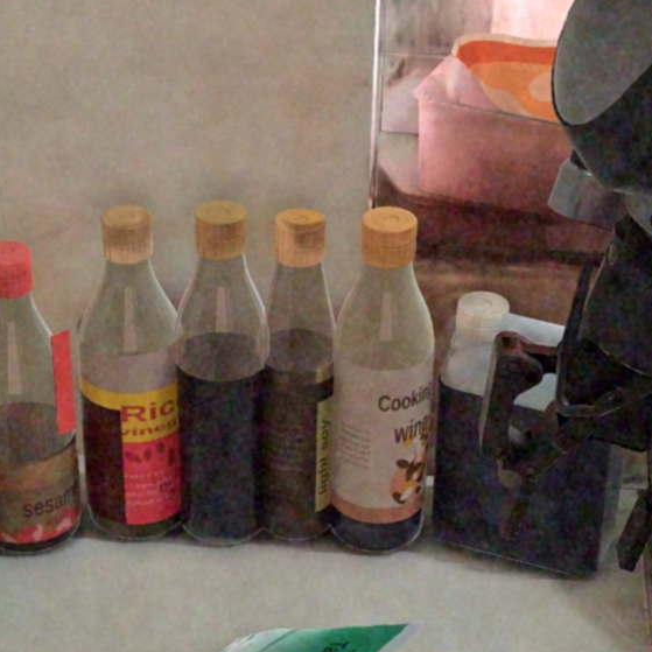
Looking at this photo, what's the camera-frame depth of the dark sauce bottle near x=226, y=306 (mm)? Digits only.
1129

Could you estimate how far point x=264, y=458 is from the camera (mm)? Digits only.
1197

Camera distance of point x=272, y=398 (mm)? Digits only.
1166

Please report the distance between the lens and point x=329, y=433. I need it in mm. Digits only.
1188

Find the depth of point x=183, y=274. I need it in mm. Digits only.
1222

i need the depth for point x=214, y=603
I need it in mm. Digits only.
1168

